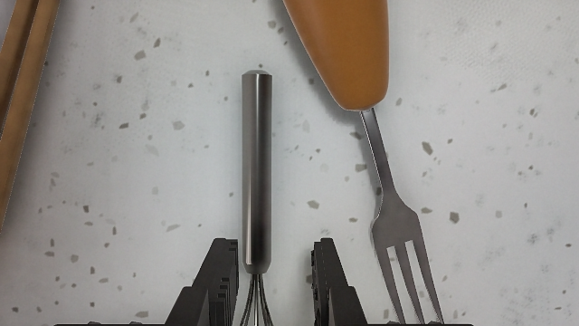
### how much left or right till im lined up with the wooden chopstick at (x=31, y=78)
[meters] No need to be exact.
Left by 0.08 m

### How far forward is pixel (x=308, y=19), measured from the fingertips along where the gripper points? [meters] No need to be exact.
About 0.01 m

### From the wrist camera view, how far is the fork from the fingertips? [meters] No need to be exact.
About 0.07 m

### If the gripper were to line up with pixel (x=308, y=19), would it shift left or right?
Right

### How far vertically does the wooden chopstick at (x=31, y=78) sit from the gripper's forward line, in the gripper's own frame? [meters] No need to be exact.
Up by 0.05 m

### What is the current distance between the fingertips and the metal whisk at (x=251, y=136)? [meters] No need to be exact.
About 0.04 m

### Distance the end effector must still advance to draw level with the wooden chopstick at (x=31, y=78)? [meters] No need to be exact.
About 0.02 m

